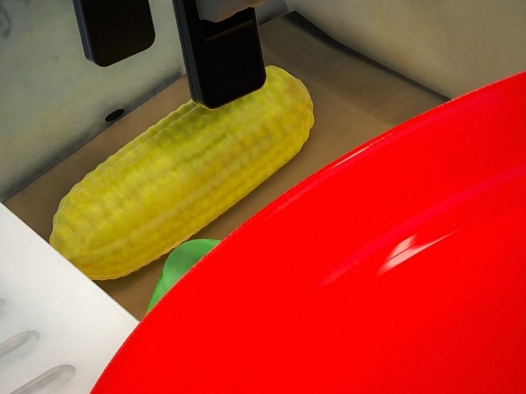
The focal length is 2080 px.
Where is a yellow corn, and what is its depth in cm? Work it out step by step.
Location: (141, 224)
Opposite edges: (149, 127), (215, 218)
Size in the image = √((215 - 149)² + (218 - 127)²) = 112 px
True size ≈ 3.2 cm
Distance from the camera = focal length · true size / size in the image = 2080 · 3.2 / 112 = 59.4 cm
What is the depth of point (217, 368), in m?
0.347
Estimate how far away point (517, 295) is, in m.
0.341
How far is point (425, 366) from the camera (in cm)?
33.4
